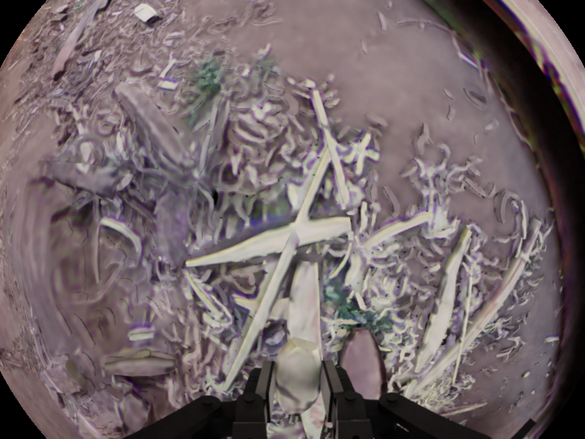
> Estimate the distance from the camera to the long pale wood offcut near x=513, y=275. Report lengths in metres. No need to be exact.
0.14 metres
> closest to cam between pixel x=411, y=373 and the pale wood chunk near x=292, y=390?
the pale wood chunk near x=292, y=390
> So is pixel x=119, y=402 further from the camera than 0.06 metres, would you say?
yes
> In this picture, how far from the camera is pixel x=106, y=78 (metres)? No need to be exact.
0.19 metres
